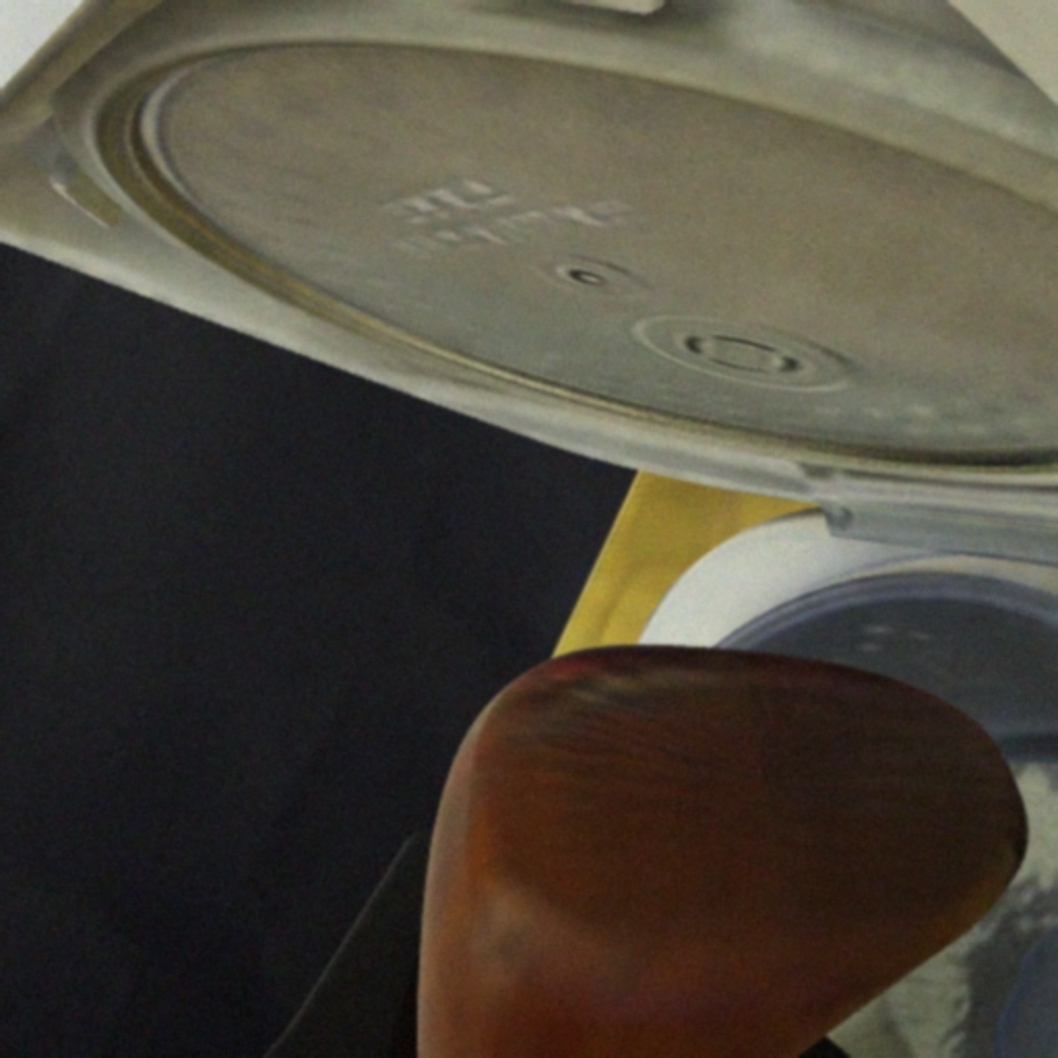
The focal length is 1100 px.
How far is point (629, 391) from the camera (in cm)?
27.7
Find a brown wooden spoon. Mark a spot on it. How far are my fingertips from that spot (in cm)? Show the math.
Where the fingertips would meet: at (532, 876), depth ≈ 10.8 cm
Brown wooden spoon: at (784, 858), depth ≈ 4.6 cm
Ahead = object depth - fingertip depth = 4.6 - 10.8 = -6.2 cm
Right of the fingertips ≈ 1.0 cm
Down from the fingertips ≈ -2.0 cm
Distance = √(ahead² + right² + down²) = √((-6.2)² + 1.0² + (-2.0)²) = 6.6 cm
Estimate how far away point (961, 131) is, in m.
0.101
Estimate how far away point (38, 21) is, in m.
0.123
